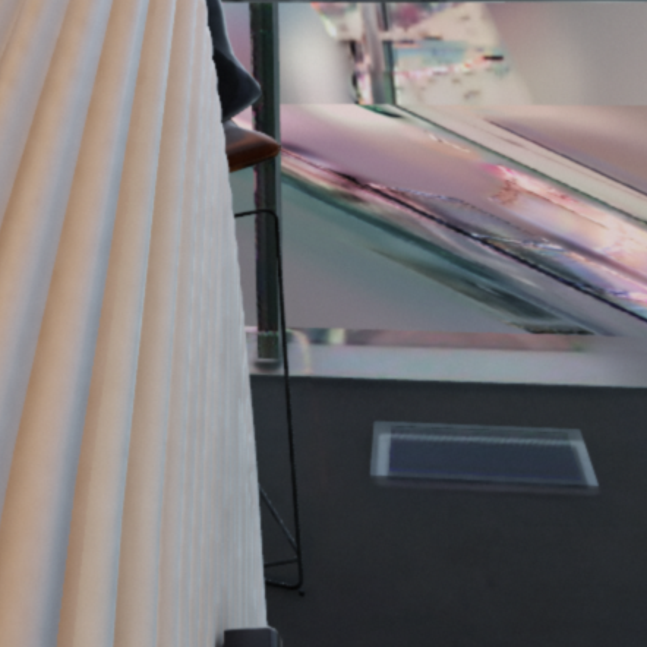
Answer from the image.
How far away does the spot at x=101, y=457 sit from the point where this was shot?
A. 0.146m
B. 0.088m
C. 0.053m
B
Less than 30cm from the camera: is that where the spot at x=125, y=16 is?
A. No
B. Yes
B
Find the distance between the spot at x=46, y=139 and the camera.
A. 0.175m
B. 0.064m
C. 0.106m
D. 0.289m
C
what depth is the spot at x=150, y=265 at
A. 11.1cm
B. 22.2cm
A
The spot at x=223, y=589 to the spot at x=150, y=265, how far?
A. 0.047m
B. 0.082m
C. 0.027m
A
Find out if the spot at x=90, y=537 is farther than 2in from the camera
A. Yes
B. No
A
